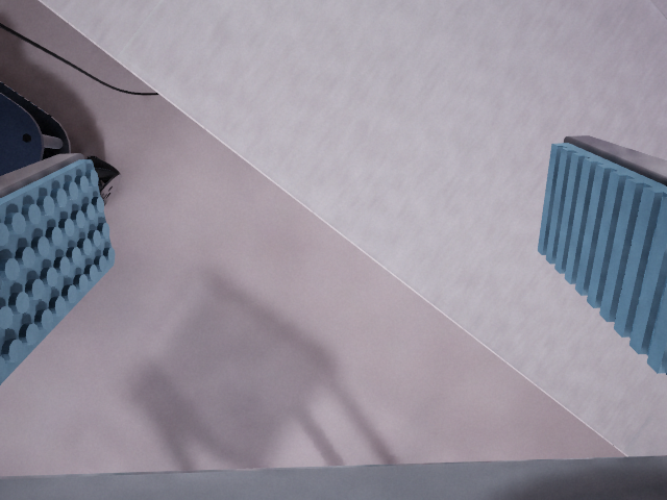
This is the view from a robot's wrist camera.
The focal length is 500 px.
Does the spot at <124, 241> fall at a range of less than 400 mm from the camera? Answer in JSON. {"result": false}
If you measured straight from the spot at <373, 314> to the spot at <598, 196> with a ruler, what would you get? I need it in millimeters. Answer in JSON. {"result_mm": 1141}
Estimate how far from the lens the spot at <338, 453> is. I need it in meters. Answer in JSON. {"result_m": 1.241}
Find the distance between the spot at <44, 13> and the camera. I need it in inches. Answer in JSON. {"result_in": 38.5}
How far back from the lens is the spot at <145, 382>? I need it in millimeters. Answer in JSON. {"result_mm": 1121}
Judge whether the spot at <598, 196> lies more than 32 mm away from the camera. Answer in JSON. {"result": true}
